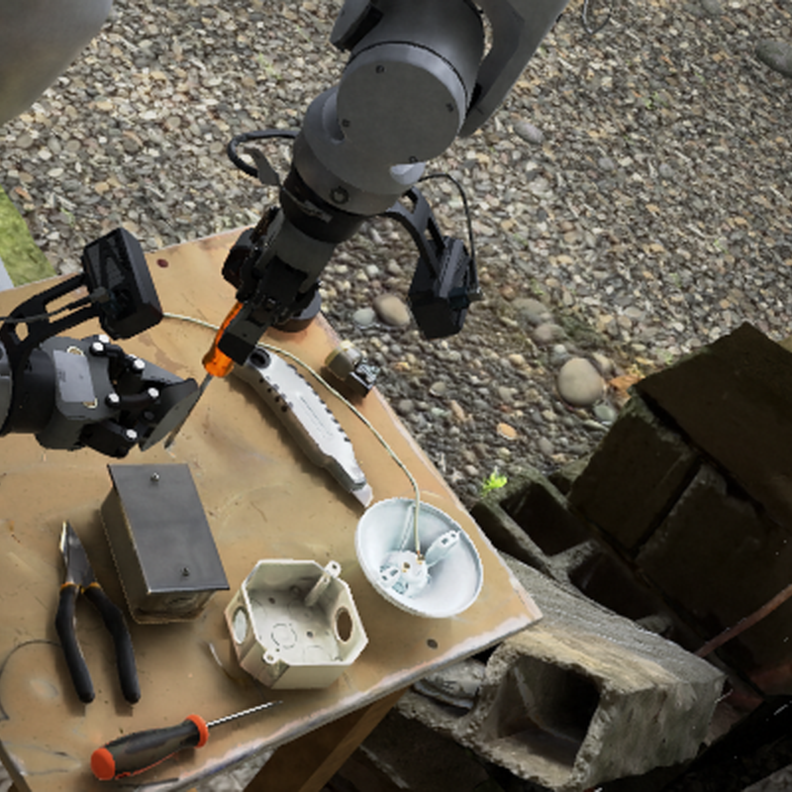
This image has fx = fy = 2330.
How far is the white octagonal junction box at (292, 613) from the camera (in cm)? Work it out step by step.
Real size: about 9.6 cm
Opposite edges: (277, 560), (313, 686)
Apparent size = sqrt((313 - 277)^2 + (686 - 560)^2) = 131 px
Distance = focal length * real size / apparent size = 2330 * 9.6 / 131 = 170.7 cm
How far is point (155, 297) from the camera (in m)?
1.502
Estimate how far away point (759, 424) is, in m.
2.692
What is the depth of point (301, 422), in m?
1.829
